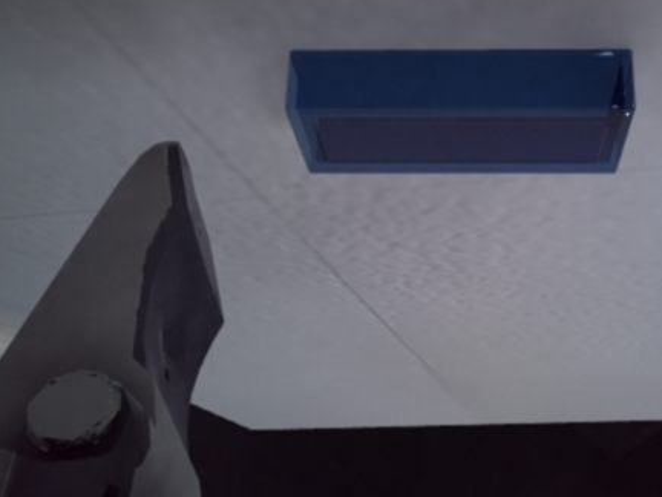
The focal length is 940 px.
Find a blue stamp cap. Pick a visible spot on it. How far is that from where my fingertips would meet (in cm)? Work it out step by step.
Where the fingertips would meet: pixel (465, 154), depth ≈ 13.0 cm
Blue stamp cap: pixel (472, 125), depth ≈ 13.3 cm
Forward = object depth - fingertip depth = 13.3 - 13.0 = 0.3 cm
Right of the fingertips ≈ 0.1 cm
Down from the fingertips ≈ -0.4 cm
Total distance = √(forward² + right² + down²) = √(0.3² + 0.1² + (-0.4)²) = 0.5 cm
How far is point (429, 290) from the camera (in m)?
0.235
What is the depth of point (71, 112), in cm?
15.3
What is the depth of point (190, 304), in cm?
11.3
